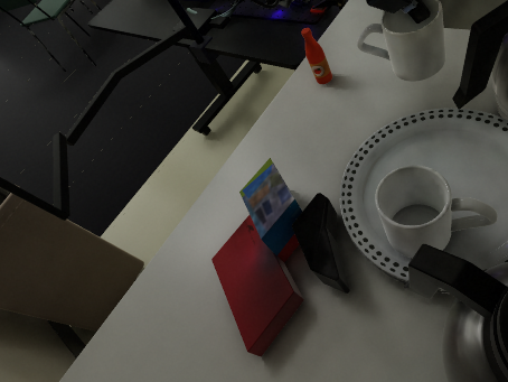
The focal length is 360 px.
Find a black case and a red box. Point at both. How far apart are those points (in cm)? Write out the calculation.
Black case: pixel (309, 226), depth ≈ 47.2 cm
Red box: pixel (263, 282), depth ≈ 46.9 cm
Difference in the image plane ≈ 9.3 cm
Depth difference = 47.2 - 46.9 = 0.3 cm
Total distance = √(difference in the image plane² + depth difference²) = √(9.3² + 0.3²) = 9.3 cm
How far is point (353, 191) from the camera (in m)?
0.505
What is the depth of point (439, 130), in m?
0.522
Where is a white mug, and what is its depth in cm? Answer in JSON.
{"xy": [415, 63], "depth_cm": 49.6}
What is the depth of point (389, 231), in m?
0.397
